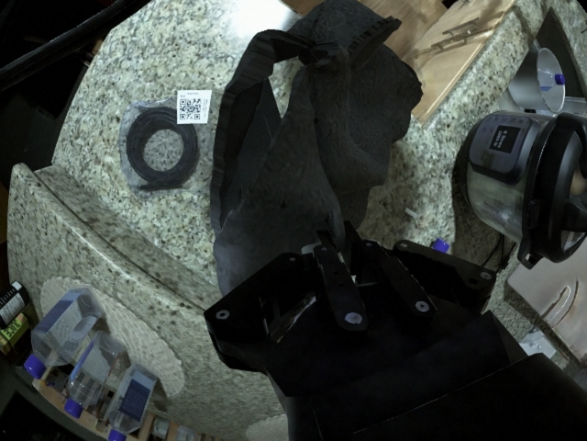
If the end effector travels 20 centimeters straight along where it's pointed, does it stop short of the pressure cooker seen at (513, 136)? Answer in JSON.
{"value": false}
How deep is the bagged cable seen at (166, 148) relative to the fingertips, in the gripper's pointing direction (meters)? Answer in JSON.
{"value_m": 0.212}
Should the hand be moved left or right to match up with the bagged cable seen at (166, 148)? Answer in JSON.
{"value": "left"}
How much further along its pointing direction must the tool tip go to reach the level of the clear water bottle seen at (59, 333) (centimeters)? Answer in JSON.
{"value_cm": 0.7}
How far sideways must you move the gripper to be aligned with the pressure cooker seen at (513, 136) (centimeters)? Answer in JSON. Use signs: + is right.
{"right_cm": 29.0}
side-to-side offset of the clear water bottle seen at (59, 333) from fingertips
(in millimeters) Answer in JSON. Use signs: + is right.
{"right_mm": -358}
